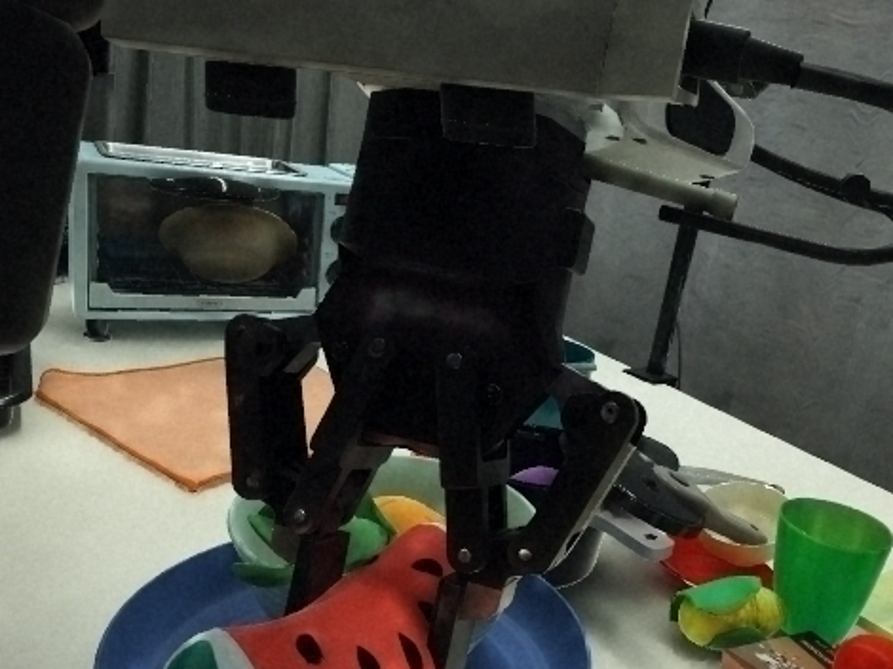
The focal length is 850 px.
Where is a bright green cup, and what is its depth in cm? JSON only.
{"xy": [835, 552], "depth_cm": 54.2}
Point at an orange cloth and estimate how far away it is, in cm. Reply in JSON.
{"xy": [192, 413], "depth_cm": 79.8}
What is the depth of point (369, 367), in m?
0.259
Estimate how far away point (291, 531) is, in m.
0.264
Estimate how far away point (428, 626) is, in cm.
26.0
